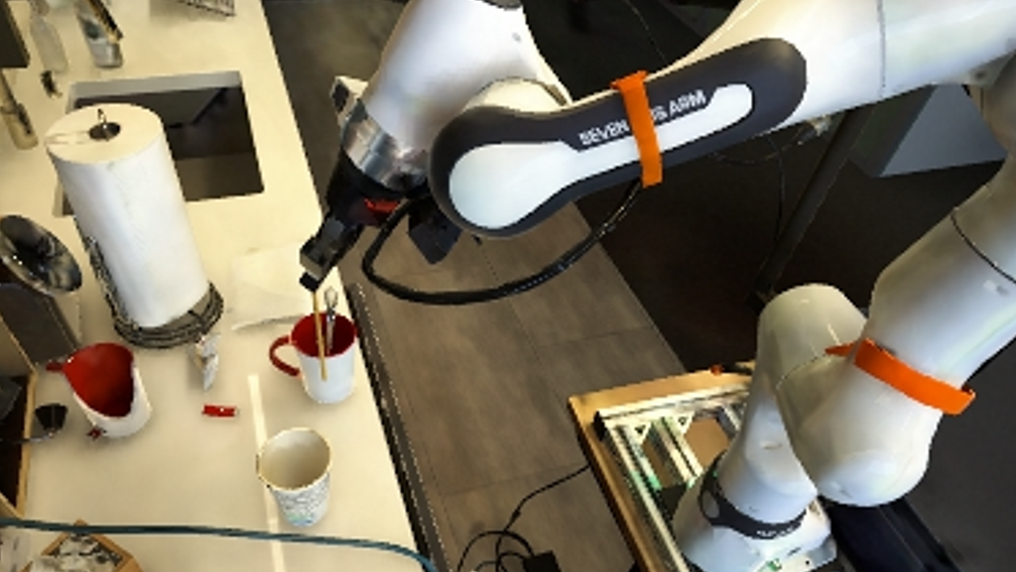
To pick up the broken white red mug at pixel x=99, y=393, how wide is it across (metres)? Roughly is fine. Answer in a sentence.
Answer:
The span of the broken white red mug at pixel x=99, y=393 from edge to edge is 0.09 meters.
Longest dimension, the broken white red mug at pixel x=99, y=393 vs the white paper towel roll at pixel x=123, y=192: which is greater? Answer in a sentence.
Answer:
In actual size, the bigger of the white paper towel roll at pixel x=123, y=192 and the broken white red mug at pixel x=99, y=393 is the white paper towel roll.
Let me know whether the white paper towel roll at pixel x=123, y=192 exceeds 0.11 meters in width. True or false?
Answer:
true
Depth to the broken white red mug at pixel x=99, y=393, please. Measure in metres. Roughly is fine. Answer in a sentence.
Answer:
Relative to the camera, the broken white red mug at pixel x=99, y=393 sits at a depth of 0.94 meters.
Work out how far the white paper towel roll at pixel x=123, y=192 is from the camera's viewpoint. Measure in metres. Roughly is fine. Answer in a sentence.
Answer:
Along the camera's viewing axis, the white paper towel roll at pixel x=123, y=192 is 0.85 meters out.
